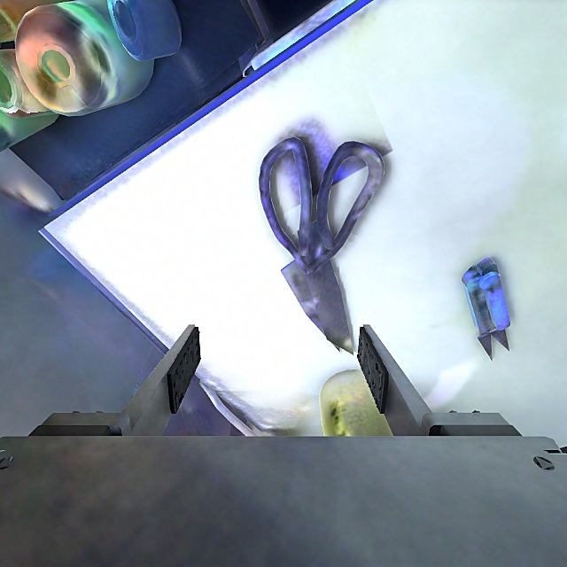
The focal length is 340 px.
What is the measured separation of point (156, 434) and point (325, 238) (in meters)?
0.18

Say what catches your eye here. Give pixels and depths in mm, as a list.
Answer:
- blue thread snips [485, 277]: 280 mm
- purple scissors [324, 303]: 303 mm

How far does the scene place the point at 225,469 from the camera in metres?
0.09

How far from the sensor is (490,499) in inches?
3.18

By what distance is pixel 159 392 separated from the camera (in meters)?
0.14

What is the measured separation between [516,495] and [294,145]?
0.20m

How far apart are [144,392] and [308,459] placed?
7.8 cm

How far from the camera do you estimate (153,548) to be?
70 millimetres

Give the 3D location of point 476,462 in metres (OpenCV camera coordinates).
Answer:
(0.052, 0.048, 0.091)

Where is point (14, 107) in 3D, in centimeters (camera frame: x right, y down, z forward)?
(-20.5, -13.4, 25.9)

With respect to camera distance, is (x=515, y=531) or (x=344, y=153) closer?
(x=515, y=531)

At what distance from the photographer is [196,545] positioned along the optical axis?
0.07 m

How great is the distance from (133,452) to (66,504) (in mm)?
18

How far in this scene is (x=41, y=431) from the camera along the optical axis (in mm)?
107

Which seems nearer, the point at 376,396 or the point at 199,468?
the point at 199,468

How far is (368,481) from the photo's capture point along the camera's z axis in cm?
8.6

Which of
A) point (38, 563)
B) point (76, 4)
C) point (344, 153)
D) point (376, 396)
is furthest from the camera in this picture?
point (76, 4)

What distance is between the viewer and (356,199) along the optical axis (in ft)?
0.81
